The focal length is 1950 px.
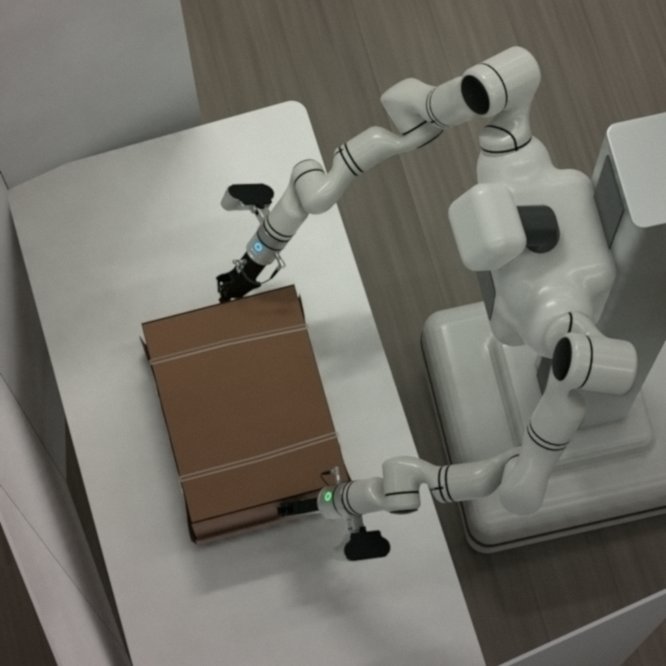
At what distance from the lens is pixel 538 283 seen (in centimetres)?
299.4

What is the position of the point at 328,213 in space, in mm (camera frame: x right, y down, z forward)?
(-9, -227, 3692)

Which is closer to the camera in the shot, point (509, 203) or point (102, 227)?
point (509, 203)

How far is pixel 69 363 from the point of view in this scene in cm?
360.7

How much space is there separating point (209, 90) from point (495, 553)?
1.275m

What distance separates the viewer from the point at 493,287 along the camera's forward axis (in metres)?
3.071

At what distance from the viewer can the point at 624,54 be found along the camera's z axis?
4.598m

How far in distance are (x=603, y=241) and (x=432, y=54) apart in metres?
1.671

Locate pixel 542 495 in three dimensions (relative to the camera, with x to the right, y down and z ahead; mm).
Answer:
(323, 252, 3017)

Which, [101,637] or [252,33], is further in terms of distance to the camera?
[252,33]

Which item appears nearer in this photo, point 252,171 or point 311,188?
point 311,188

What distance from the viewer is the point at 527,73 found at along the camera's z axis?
9.892ft

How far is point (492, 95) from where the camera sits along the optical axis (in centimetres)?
298.7

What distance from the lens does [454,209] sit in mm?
2948

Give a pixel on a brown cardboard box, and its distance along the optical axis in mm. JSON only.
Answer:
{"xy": [260, 367], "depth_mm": 3446}

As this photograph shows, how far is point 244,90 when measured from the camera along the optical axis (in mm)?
4578

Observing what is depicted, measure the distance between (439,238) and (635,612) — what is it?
6.697 ft

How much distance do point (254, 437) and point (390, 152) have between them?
1.825 ft
